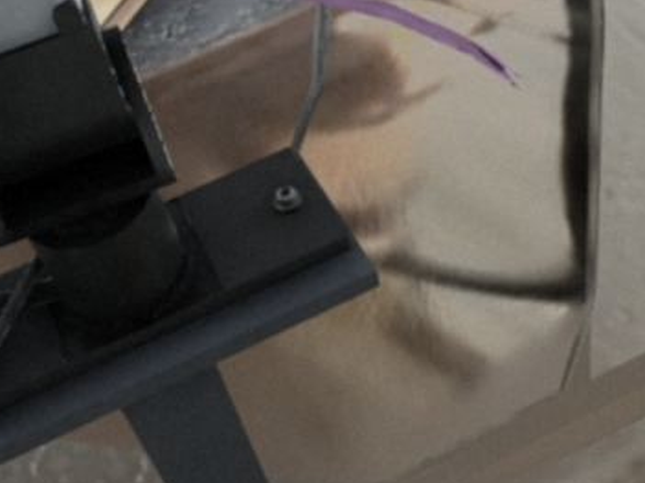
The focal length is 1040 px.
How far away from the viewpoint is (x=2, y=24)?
394 millimetres

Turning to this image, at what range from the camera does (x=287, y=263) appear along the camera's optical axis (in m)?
0.493

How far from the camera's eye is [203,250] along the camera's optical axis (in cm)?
50.9

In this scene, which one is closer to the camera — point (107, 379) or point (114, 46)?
point (114, 46)

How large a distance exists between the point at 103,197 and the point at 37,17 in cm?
8.4

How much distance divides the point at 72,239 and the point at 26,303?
2.60 inches

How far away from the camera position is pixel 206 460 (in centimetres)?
57.9

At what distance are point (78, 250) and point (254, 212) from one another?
10.4 cm

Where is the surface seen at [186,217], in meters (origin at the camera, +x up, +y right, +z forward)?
(0.012, -0.069, 0.526)

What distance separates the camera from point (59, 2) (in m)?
0.396

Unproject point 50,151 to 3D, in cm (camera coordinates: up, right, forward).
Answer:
(3.7, -11.3, 42.7)

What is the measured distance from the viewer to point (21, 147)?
42.0cm

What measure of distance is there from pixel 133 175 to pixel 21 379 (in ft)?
0.366

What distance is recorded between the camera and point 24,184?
1.490ft

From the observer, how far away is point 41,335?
1.609 feet

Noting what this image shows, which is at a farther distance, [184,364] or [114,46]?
[184,364]

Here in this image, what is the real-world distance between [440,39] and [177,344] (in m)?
0.188

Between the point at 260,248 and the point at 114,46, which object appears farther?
the point at 260,248

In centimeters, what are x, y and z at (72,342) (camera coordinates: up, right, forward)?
(-4.7, -11.7, 48.5)

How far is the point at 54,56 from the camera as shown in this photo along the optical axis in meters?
0.402
